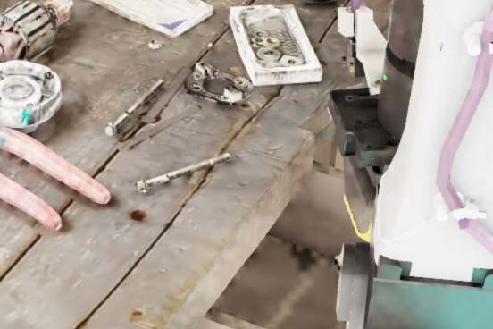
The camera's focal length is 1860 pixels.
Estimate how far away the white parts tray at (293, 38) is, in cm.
129.2
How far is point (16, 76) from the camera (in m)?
1.232
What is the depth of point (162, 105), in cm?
125.1
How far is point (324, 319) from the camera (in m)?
1.256
